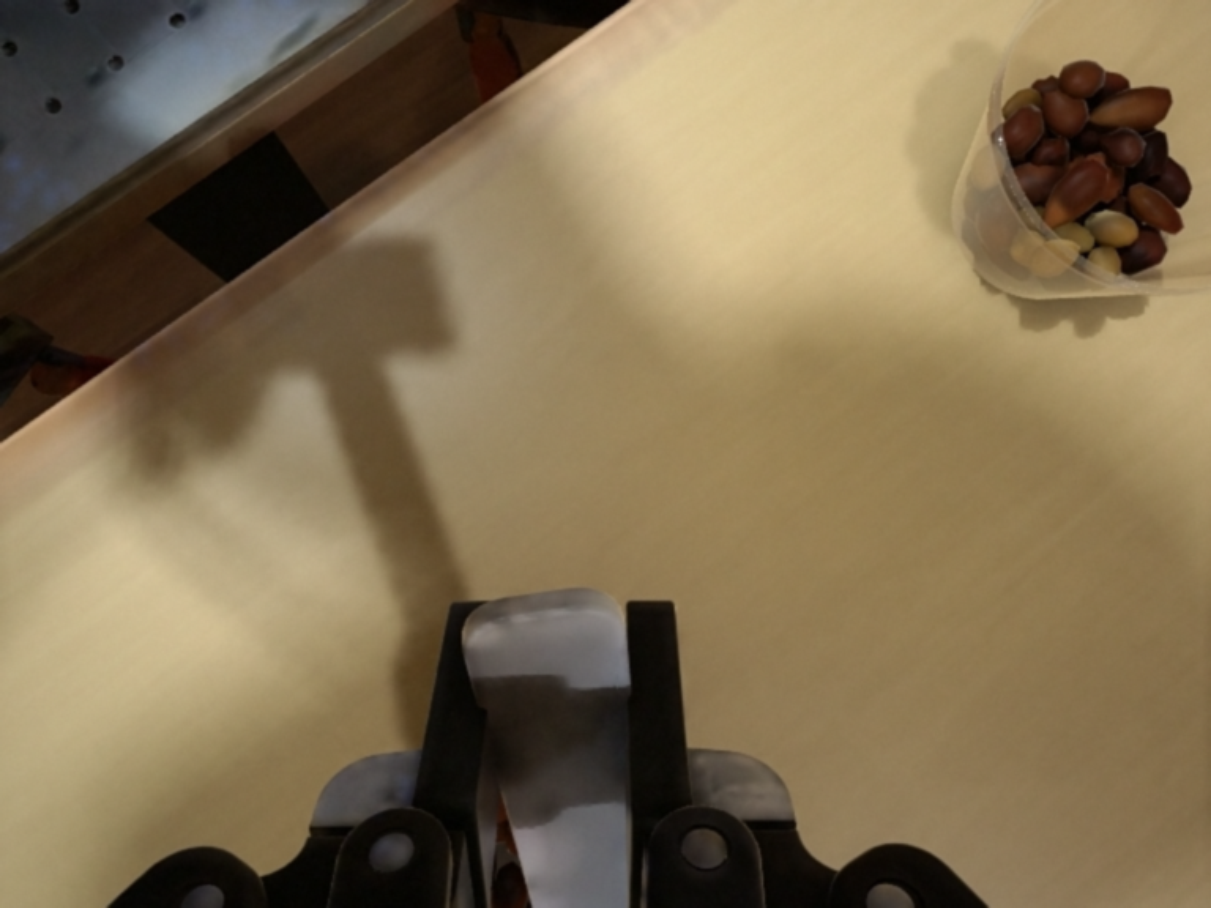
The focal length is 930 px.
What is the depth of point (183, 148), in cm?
32.0
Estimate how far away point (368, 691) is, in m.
0.272
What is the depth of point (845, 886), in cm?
9.4
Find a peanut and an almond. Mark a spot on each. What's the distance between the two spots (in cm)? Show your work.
Peanut: at (1102, 223), depth: about 26.3 cm
Almond: at (1158, 101), depth: about 25.9 cm
Offset in the image plane: about 3.5 cm
Depth offset = 26.3 - 25.9 = 0.4 cm
Straight-line distance = sqrt(offset in the image plane^2 + depth offset^2) = sqrt(3.5^2 + 0.4^2) = 3.5 cm
